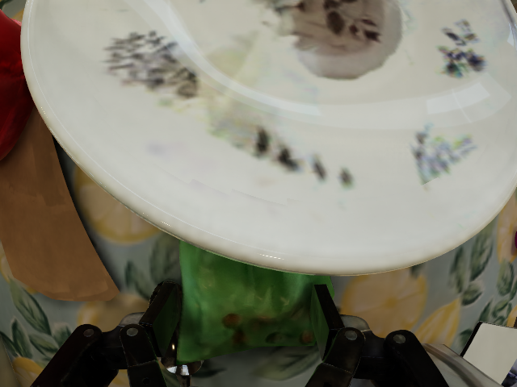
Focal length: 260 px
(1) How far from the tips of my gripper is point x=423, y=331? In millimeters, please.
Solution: About 158 mm.
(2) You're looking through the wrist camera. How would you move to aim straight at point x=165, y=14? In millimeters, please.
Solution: 50 mm left, 165 mm up.
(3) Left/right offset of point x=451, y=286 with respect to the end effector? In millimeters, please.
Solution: 169 mm right.
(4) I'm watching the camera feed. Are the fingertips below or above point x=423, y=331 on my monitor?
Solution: Above.
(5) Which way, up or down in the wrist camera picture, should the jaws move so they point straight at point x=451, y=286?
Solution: Down.
